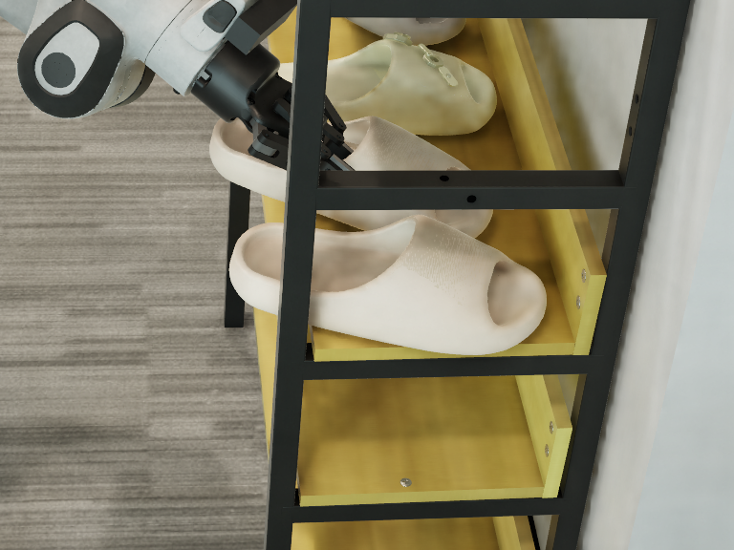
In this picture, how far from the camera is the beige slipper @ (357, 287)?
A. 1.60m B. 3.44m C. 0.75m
A
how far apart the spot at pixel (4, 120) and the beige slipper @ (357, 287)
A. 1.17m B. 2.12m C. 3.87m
A
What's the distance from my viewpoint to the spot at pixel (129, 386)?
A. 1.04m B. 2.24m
B
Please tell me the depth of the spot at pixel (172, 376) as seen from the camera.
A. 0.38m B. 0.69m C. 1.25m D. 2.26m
D
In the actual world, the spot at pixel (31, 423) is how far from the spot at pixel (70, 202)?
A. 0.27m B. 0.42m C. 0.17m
B
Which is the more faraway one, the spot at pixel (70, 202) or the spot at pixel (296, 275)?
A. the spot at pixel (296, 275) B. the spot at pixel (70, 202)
B
